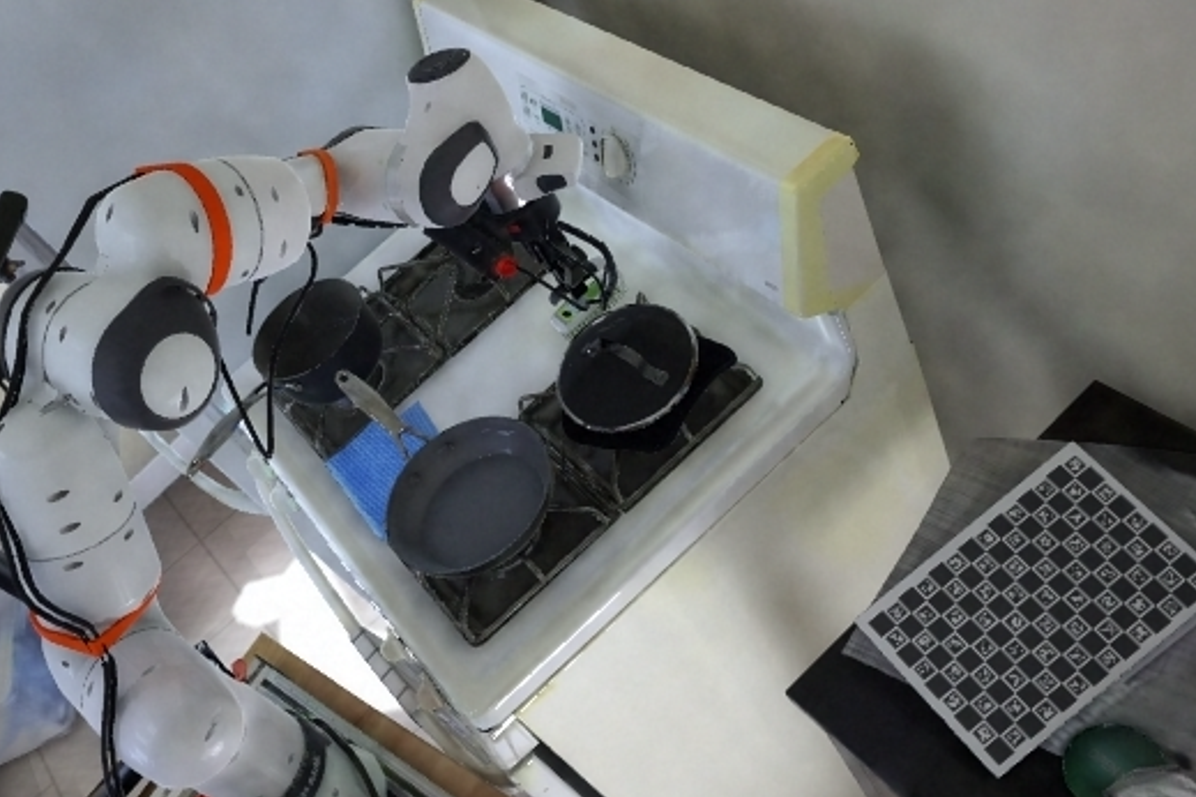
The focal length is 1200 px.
the calibration checkerboard at x=1045, y=588 tip-to-tip length ... 0.30 m.
3D dist the calibration checkerboard at x=1045, y=588 to the grey frying pan at x=489, y=510 ... 0.59 m.
